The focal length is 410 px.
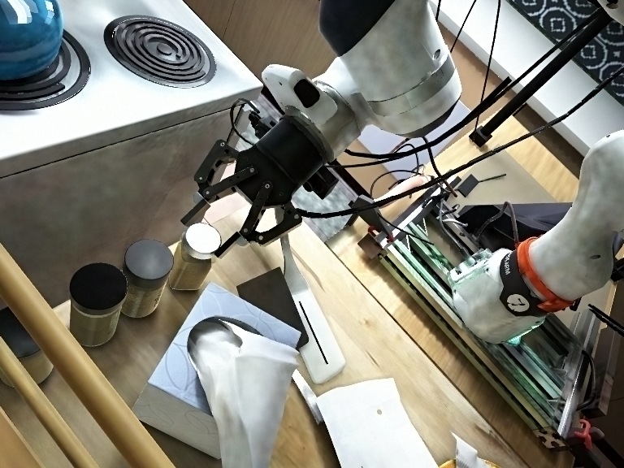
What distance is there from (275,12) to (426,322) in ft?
6.032

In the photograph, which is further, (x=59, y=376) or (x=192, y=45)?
(x=192, y=45)

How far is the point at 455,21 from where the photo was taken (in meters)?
1.563

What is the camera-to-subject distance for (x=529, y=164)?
134.2cm

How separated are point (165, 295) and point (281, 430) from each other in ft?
0.728

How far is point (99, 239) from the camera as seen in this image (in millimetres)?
865

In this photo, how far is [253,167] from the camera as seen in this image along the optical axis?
0.473 m

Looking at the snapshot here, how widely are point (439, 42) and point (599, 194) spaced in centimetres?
35.0

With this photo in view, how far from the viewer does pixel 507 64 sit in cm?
156.3

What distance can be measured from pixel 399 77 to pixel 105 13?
2.138 feet

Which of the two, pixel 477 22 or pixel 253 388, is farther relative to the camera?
pixel 477 22

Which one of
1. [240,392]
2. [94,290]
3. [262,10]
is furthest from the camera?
[262,10]

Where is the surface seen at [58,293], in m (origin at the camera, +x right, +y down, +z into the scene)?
(-0.578, 0.136, 0.928)

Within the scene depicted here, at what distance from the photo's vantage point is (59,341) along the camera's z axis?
0.114 meters

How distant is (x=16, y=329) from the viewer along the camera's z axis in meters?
0.341

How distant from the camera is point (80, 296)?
14.79 inches

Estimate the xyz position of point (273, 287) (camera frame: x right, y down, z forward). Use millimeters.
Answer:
(-52, 71, 545)
